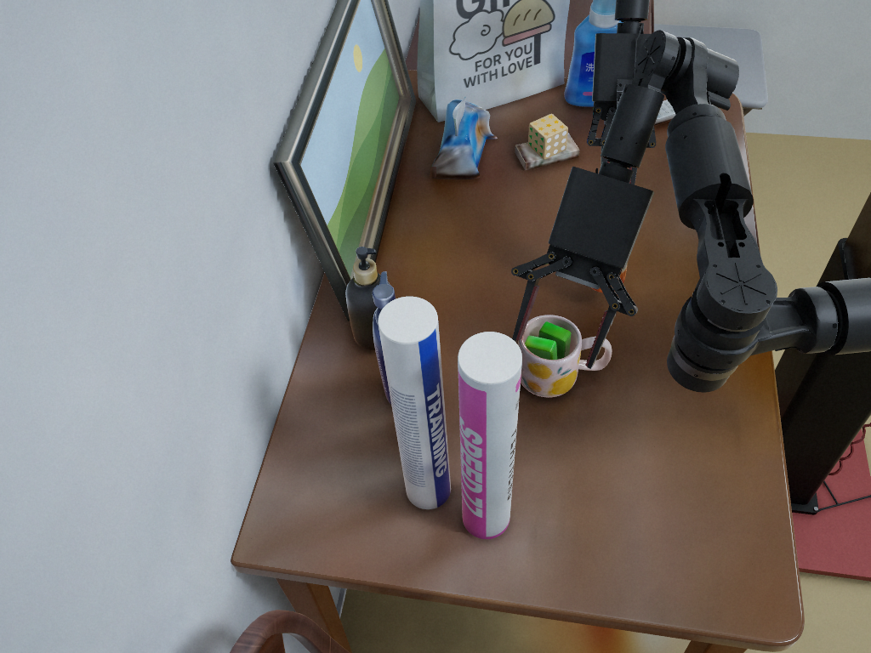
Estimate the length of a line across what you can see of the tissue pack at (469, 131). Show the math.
True size ~ 15.7 cm
Opposite edges: (457, 179), (476, 105)
Apparent size = sqrt((476 - 457)**2 + (179 - 105)**2) = 76 px
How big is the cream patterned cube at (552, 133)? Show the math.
True size ~ 8.8 cm
Opposite edges: (529, 145), (567, 127)
Apparent size = sqrt((567 - 529)**2 + (145 - 127)**2) = 42 px
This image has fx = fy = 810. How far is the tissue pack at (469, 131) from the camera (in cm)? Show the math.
Depth = focal length * true size / apparent size = 810 * 15.7 / 76 = 167.3 cm
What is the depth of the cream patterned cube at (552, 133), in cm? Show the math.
Depth = focal length * true size / apparent size = 810 * 8.8 / 42 = 169.7 cm
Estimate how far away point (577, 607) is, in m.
1.089
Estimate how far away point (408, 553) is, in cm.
114.8
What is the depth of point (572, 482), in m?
1.203
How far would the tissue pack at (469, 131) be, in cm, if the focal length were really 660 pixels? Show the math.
Depth = focal length * true size / apparent size = 660 * 15.7 / 76 = 136.3 cm
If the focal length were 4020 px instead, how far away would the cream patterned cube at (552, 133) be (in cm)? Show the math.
Depth = focal length * true size / apparent size = 4020 * 8.8 / 42 = 842.3 cm
